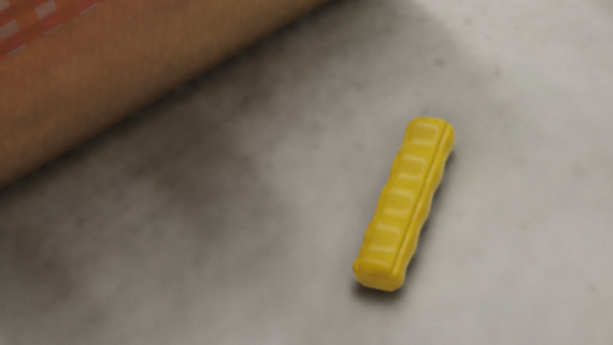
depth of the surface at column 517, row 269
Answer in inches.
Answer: 13.7 inches
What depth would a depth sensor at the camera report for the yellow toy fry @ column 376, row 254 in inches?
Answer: 13.6 inches
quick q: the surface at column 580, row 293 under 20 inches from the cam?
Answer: yes
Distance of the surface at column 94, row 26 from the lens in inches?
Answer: 14.1 inches
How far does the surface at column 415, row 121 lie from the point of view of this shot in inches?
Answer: 14.5 inches
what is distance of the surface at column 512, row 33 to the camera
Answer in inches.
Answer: 15.6 inches
